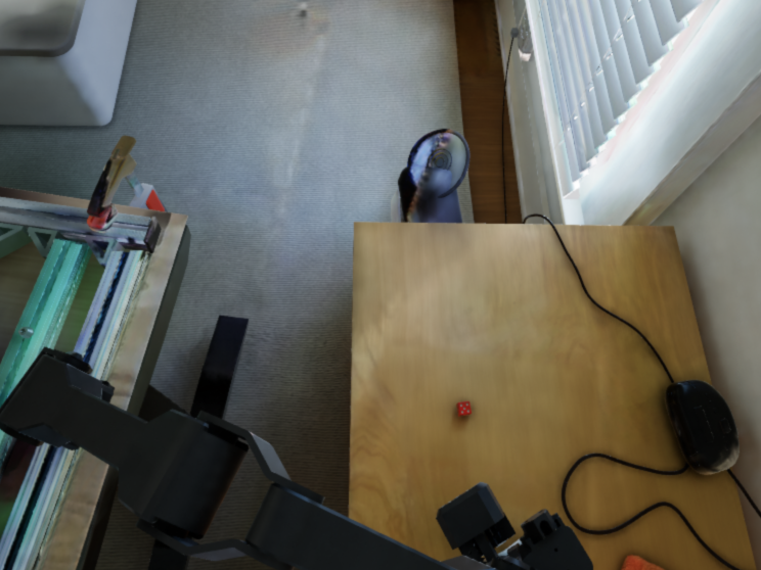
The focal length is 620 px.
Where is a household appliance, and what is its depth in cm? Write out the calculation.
Location: (418, 186)
Edge pixels: (401, 173), (462, 180)
Apparent size = sqrt((462 - 401)^2 + (180 - 173)^2) = 61 px
Real size ≈ 15.0 cm
Distance from the camera = focal length * real size / apparent size = 620 * 15.0 / 61 = 152.5 cm
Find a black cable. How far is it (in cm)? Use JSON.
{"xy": [662, 503], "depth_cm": 74.3}
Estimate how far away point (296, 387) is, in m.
1.499
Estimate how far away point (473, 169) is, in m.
1.833
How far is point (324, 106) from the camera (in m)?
1.881
